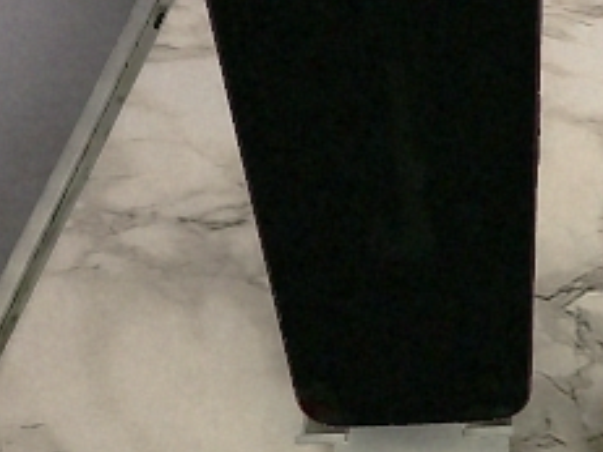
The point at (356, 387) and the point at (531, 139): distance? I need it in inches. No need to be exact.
I get 4 in.
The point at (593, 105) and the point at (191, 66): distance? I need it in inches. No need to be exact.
I get 8 in.
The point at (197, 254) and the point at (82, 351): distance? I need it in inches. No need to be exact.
I get 2 in.
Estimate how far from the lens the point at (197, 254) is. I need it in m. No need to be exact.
0.32 m, roughly.
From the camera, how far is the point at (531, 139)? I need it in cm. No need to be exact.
15 cm.
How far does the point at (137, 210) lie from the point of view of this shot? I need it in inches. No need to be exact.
13 in from the camera.
